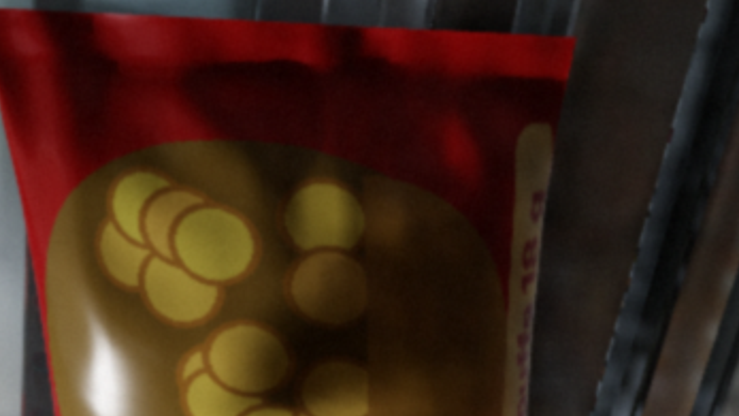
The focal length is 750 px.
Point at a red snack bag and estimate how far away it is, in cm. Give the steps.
Pixel: (354, 370)
Opposite edges: (40, 319), (530, 344)
Size in pixels = sqrt((530 - 40)**2 + (344 - 319)**2) = 491 px
Physical size ~ 7.1 cm
Distance from the camera = focal length * physical size / size in pixels = 750 * 7.1 / 491 = 10.8 cm
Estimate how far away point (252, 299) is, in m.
0.098
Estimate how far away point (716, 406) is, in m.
0.164
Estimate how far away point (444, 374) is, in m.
0.104
